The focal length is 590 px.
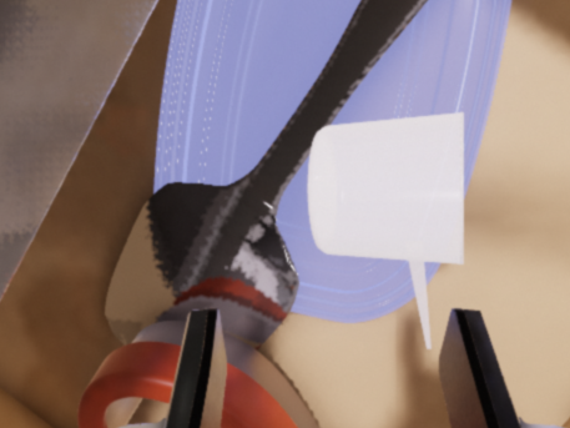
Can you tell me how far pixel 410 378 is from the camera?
23.9 cm

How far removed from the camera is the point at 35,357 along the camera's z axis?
11.03 inches

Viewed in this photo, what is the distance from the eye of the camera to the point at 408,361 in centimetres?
23.8

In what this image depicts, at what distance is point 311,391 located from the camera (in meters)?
0.250

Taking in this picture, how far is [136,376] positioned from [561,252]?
0.159 metres

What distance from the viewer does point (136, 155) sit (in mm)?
249

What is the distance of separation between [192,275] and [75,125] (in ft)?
0.570

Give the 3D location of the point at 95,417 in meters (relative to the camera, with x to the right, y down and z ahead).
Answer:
(-0.067, 0.072, 0.211)

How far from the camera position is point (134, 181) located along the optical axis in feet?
0.825

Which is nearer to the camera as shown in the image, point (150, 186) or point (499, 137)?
point (499, 137)

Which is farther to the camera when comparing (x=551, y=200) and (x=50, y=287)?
(x=50, y=287)

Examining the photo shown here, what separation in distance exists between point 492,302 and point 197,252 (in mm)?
115

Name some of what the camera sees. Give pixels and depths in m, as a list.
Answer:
- spatula [183,247]: 0.229 m

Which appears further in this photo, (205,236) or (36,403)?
(36,403)

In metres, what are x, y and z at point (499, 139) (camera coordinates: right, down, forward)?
(0.078, -0.027, 0.215)

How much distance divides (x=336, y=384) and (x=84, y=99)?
0.210 meters

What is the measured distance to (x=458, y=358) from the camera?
0.122 m

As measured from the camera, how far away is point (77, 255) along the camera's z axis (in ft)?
0.868
